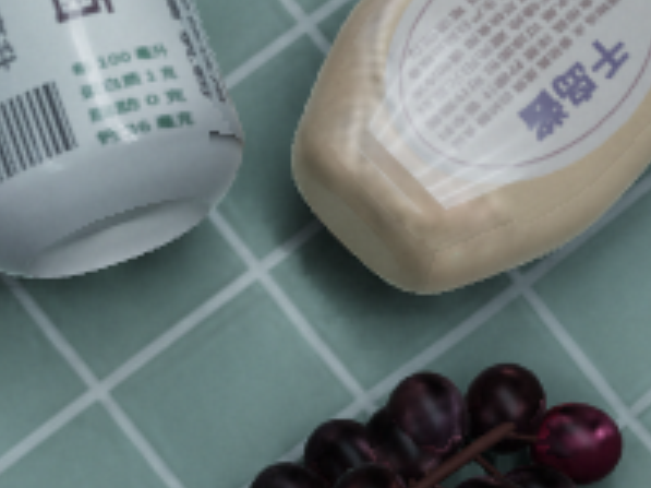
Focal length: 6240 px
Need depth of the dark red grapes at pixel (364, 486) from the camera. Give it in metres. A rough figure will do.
~1.4 metres
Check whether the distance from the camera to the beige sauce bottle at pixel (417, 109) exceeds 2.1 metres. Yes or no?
no
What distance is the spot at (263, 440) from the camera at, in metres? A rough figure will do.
~1.4 metres
